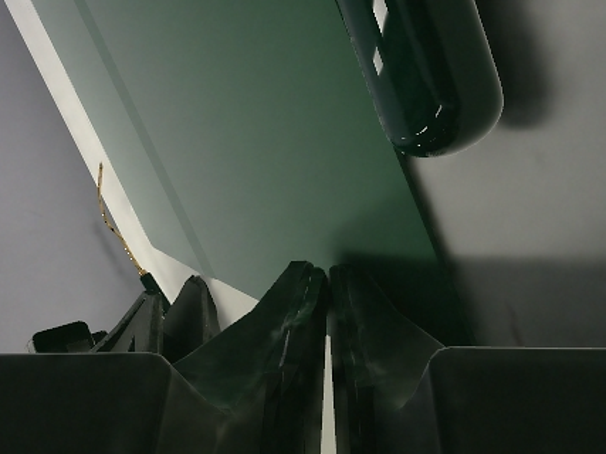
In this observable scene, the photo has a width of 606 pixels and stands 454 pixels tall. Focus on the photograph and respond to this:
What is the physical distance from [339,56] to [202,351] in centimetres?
5.1

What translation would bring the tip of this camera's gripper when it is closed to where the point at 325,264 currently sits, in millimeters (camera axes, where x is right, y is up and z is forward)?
(0, -3, 14)

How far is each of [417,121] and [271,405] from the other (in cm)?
3.7

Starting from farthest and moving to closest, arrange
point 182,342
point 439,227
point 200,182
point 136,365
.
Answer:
point 182,342 > point 200,182 > point 439,227 > point 136,365

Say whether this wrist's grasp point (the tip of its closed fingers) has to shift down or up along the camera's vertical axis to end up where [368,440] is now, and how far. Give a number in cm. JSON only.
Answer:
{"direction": "down", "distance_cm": 1.8}

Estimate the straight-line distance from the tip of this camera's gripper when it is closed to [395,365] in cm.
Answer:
6.2

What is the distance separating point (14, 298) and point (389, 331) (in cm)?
86.5

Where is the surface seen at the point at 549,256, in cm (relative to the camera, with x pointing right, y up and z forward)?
(3.2, -0.4, 8.4)

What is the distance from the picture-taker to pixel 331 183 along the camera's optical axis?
0.131 m

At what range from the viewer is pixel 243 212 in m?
0.206

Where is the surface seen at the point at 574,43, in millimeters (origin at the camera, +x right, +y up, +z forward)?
(27, 19, 65)

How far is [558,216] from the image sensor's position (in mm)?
79

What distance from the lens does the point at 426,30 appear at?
2.63 inches

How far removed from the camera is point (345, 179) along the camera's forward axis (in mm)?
124

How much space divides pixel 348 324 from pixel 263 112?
6.4 centimetres

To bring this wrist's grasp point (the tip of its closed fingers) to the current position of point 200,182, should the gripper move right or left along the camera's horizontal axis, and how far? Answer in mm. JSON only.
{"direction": "left", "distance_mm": 44}

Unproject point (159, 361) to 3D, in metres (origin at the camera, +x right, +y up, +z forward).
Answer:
(-0.008, -0.007, 0.035)

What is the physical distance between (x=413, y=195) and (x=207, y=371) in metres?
0.044

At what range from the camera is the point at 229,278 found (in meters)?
0.283

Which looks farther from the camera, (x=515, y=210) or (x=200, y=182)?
(x=200, y=182)

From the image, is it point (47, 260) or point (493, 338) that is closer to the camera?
point (493, 338)

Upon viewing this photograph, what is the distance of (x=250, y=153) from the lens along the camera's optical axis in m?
0.171

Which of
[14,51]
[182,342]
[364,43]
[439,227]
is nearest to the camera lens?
[364,43]

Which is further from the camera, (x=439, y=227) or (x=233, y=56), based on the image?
(x=233, y=56)

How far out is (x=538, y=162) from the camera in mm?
77

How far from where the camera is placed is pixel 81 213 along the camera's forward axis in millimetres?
891

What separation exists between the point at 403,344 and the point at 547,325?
2.0 cm
